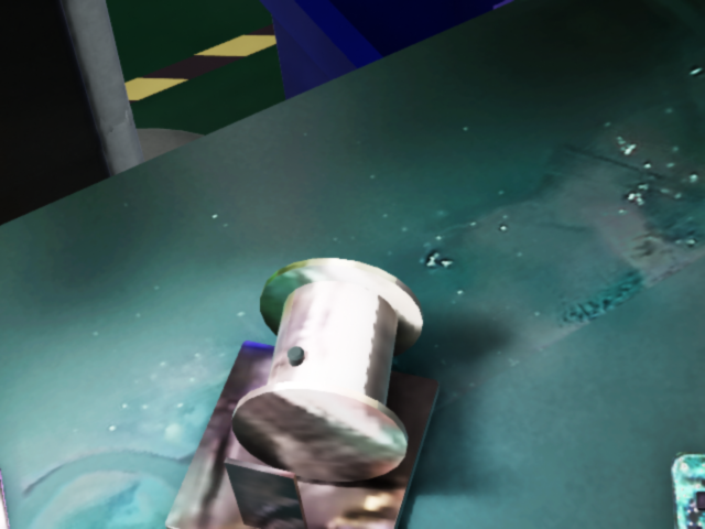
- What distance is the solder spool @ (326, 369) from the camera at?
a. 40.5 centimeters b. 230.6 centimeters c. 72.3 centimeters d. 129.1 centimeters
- a
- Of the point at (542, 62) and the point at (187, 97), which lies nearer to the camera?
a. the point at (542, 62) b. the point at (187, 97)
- a
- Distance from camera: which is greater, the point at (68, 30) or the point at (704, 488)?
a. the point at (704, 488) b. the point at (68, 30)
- b
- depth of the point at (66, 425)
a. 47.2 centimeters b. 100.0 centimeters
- a
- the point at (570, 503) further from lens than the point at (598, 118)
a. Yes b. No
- b
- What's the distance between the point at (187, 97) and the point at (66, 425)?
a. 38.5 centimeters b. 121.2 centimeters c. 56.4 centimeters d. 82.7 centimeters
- b
